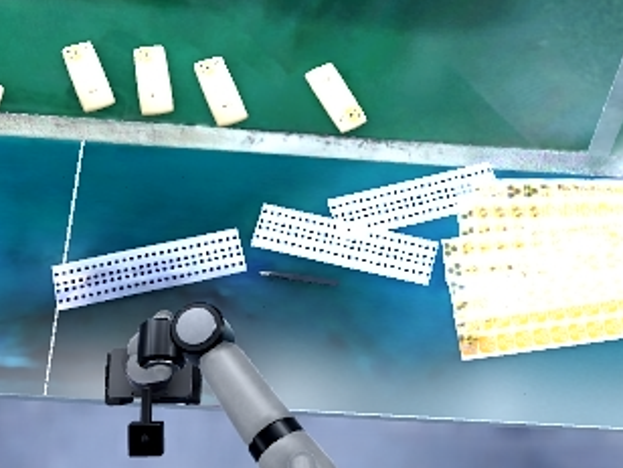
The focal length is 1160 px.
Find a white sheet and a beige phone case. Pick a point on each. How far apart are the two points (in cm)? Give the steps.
White sheet: at (69, 280), depth: about 184.8 cm
Beige phone case: at (158, 88), depth: about 199.3 cm
Difference across the image: about 34.9 cm
Depth difference = 199.3 - 184.8 = 14.5 cm
Straight-line distance = sqrt(difference across the image^2 + depth difference^2) = sqrt(34.9^2 + 14.5^2) = 37.8 cm
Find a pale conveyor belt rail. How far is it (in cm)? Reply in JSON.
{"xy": [587, 165], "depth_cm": 200.8}
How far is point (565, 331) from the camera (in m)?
1.881
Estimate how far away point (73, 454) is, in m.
2.494
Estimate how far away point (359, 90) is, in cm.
203.5
